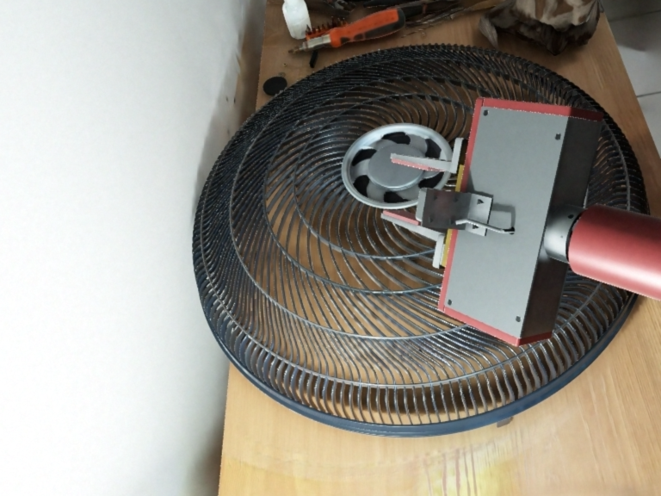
Compare the black fan @ (x=292, y=108) with point (x=33, y=331): which one is closer to the camera?

point (x=33, y=331)

Compare point (x=594, y=259) with point (x=384, y=41): which one is closer to the camera?

point (x=594, y=259)

Compare point (x=190, y=448) with point (x=430, y=220): which one is closer to the camera?

point (x=430, y=220)

